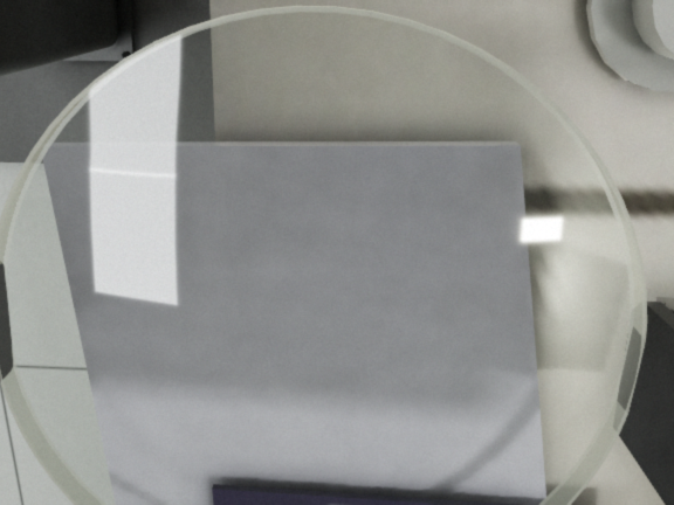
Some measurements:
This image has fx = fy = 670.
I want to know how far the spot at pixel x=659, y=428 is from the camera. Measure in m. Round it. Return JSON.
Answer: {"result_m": 0.07}
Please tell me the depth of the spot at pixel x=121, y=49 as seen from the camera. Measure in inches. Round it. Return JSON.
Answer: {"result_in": 34}
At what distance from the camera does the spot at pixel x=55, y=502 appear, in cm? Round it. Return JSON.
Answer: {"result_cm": 123}
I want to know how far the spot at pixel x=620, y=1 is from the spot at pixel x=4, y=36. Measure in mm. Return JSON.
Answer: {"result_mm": 612}
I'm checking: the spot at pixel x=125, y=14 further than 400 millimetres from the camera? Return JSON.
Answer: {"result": true}
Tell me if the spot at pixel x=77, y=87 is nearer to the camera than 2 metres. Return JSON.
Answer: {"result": true}
